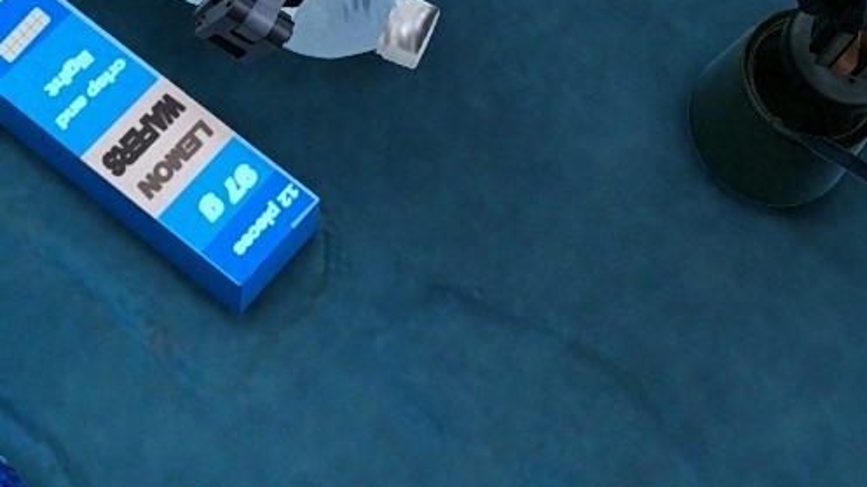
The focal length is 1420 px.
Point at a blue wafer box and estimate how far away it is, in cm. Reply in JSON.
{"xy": [107, 88], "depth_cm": 62.6}
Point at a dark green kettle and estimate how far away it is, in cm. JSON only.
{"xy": [747, 103], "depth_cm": 67.4}
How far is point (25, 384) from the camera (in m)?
0.62
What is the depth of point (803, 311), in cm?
71.0
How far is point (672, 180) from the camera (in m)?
0.72
